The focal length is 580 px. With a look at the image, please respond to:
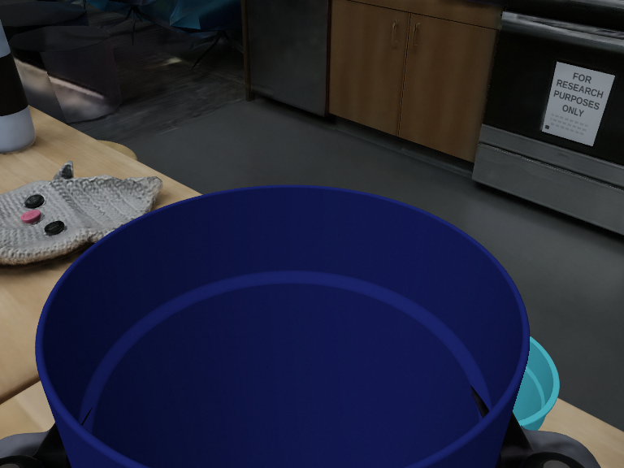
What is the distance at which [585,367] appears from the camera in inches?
70.80

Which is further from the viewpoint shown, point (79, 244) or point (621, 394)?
point (621, 394)

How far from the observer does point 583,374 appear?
1.776 m

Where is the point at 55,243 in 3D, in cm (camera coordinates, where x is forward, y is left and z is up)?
(53.0, 23.4, -0.9)

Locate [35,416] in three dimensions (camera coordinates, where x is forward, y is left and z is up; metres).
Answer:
(0.393, 0.188, -0.124)

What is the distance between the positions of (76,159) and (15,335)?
327 millimetres

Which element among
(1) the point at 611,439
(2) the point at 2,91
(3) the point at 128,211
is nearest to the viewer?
(1) the point at 611,439

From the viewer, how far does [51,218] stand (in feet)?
1.891

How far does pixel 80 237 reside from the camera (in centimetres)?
53.9

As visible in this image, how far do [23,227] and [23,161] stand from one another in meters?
0.203

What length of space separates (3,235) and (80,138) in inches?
11.17

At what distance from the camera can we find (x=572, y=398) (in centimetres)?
169.6

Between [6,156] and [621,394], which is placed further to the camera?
[621,394]

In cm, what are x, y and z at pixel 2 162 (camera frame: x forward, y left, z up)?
(72.2, 38.6, 8.9)

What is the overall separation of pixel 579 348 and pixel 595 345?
0.056 m

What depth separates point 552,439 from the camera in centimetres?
11.3

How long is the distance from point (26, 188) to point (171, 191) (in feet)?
0.496

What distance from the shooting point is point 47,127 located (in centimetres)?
81.7

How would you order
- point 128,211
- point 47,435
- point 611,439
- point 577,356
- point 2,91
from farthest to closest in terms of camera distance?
point 577,356, point 2,91, point 128,211, point 611,439, point 47,435

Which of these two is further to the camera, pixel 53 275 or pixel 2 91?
pixel 2 91

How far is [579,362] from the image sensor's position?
1.815 metres

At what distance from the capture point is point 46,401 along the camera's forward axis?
40.4 centimetres
